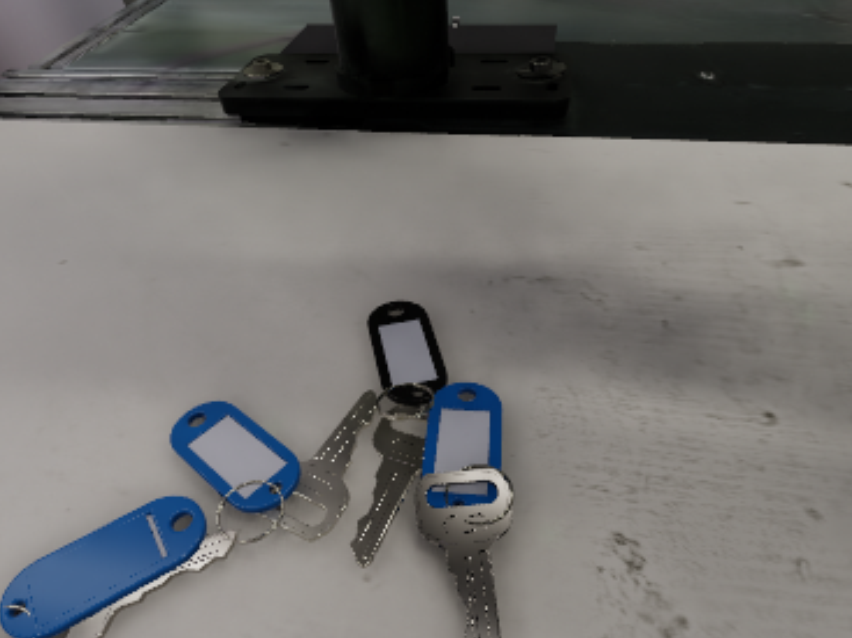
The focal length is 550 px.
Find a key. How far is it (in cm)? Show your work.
Position in the image: (446, 476)
Endpoints: (423, 534), (503, 534)
Apparent size = 503 - 423 = 80 px
Real size: about 2.0 cm
Distance = focal length * real size / apparent size = 550 * 2.0 / 80 = 13.8 cm
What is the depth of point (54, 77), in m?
0.394
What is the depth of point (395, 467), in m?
0.156
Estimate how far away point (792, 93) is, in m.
0.303
